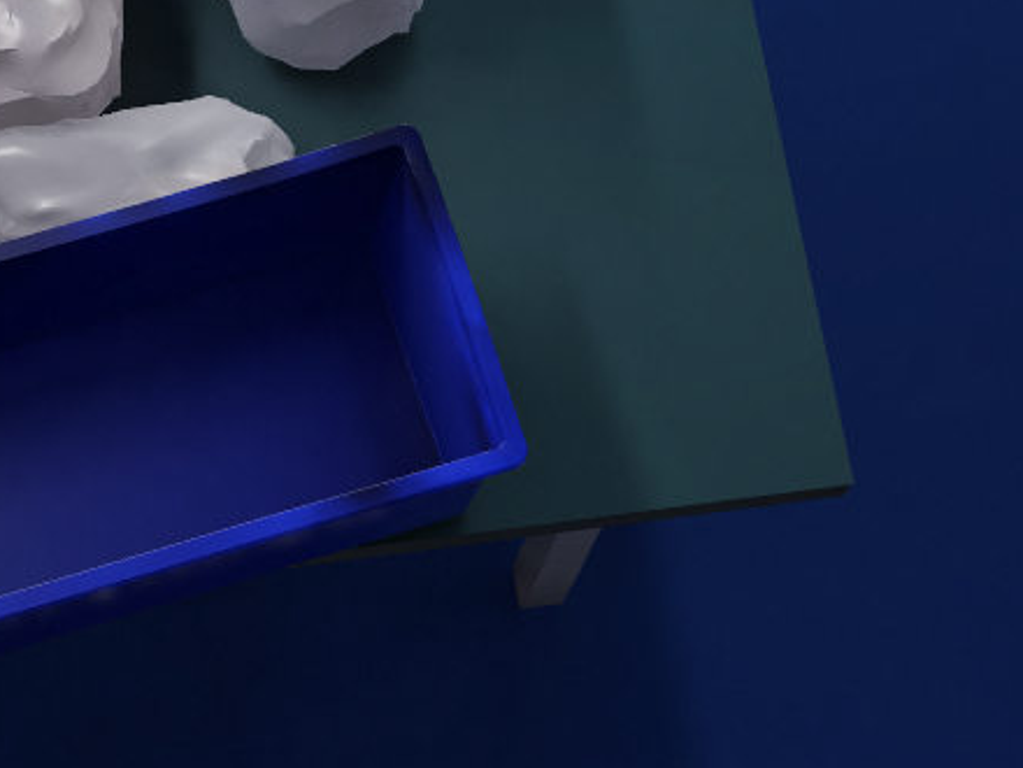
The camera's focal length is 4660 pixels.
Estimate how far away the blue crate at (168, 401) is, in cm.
342.7
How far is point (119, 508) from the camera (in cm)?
341.7
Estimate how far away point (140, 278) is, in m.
3.423
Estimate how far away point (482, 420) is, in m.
3.324
